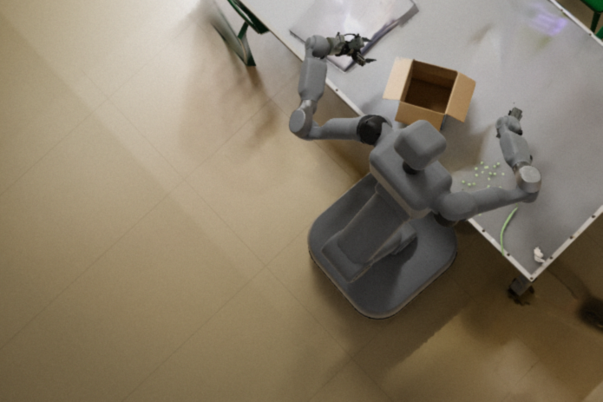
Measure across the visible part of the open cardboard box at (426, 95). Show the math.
Real size ≈ 36.3 cm
Opposite edges: (387, 84), (468, 108)
Apparent size = √((468 − 387)² + (108 − 84)²) = 84 px
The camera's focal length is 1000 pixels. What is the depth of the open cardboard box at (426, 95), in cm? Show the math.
Depth = focal length × real size / apparent size = 1000 × 36.3 / 84 = 432.1 cm
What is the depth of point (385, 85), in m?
4.579
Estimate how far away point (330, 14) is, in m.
4.650
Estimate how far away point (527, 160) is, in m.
3.970
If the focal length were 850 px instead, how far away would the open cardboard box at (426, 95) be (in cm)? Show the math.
Depth = focal length × real size / apparent size = 850 × 36.3 / 84 = 367.3 cm
